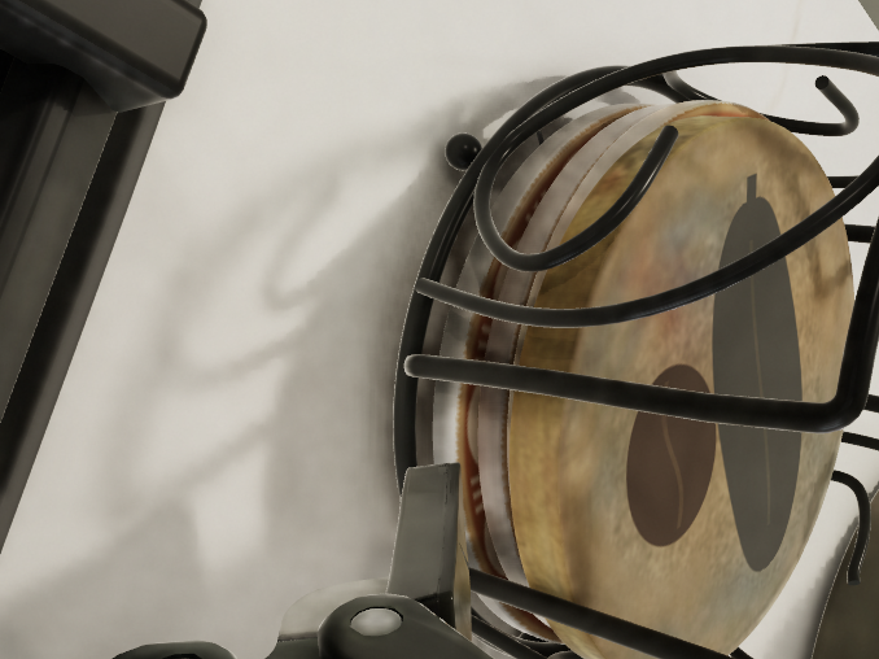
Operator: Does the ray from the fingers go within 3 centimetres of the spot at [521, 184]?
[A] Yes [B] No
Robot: B
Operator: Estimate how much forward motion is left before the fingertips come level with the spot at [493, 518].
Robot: 1.5 centimetres
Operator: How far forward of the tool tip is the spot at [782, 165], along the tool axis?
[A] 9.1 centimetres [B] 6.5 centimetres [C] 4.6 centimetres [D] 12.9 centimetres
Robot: C
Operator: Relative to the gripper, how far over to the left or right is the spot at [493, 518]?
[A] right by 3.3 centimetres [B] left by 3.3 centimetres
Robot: B
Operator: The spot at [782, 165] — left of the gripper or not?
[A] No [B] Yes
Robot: A
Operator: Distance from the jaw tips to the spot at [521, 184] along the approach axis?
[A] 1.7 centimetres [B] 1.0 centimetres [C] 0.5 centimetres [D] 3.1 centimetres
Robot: D
